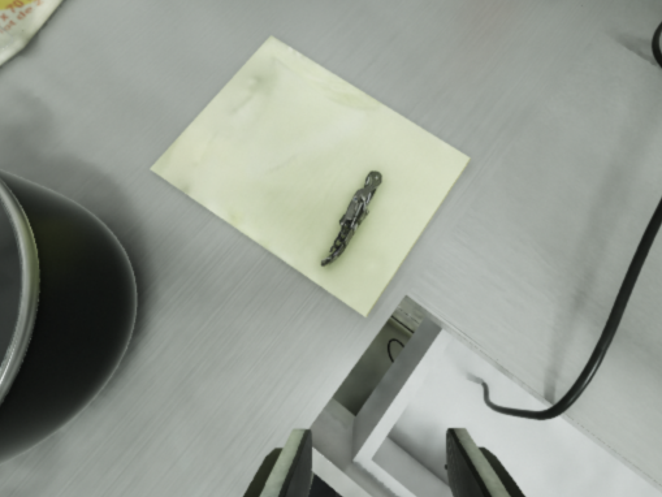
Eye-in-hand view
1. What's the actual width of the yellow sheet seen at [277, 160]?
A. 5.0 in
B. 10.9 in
B
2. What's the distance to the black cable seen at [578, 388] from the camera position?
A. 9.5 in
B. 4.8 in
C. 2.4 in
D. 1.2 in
A
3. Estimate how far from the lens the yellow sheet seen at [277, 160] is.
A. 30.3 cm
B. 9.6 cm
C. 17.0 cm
A
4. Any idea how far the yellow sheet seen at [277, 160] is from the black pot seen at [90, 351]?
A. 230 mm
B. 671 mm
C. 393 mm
A
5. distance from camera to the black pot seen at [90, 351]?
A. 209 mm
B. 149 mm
A
